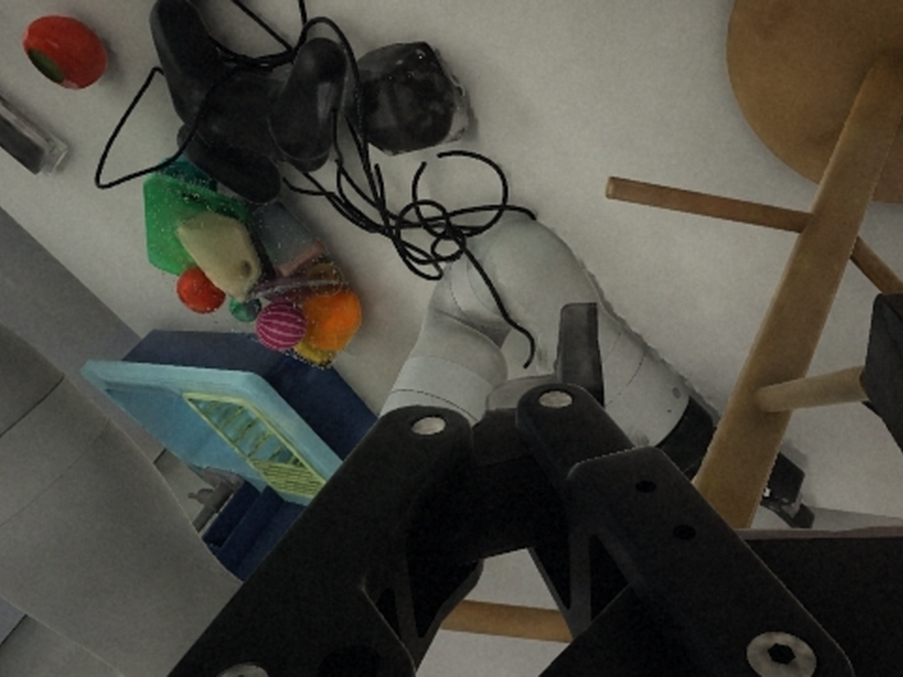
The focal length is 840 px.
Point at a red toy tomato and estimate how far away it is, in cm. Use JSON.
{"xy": [68, 40], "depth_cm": 66.3}
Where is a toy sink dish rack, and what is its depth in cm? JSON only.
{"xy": [275, 472], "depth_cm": 101.4}
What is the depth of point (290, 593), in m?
0.089
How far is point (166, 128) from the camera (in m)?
0.752
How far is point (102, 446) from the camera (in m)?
0.404
